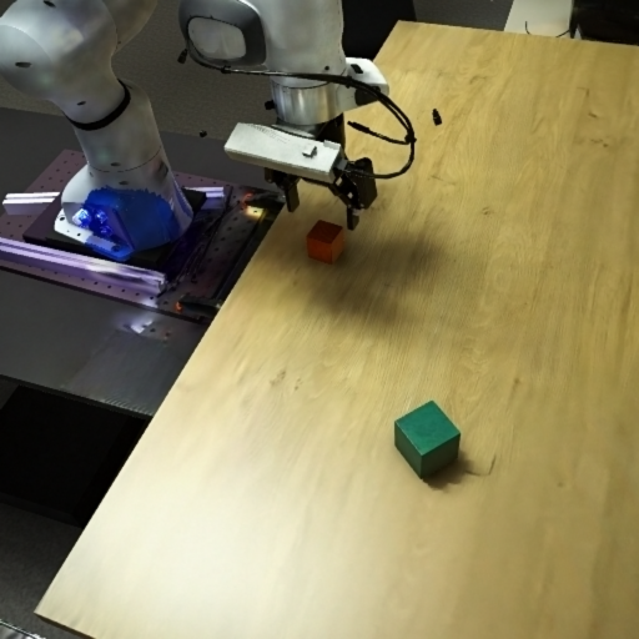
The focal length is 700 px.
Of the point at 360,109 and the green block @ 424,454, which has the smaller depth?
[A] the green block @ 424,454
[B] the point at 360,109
A

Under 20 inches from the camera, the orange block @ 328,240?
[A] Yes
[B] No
B

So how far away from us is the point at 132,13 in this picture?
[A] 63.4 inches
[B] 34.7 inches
B

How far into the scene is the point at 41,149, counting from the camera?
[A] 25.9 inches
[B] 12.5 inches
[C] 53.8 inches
C

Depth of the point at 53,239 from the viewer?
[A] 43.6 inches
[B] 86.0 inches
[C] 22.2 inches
A

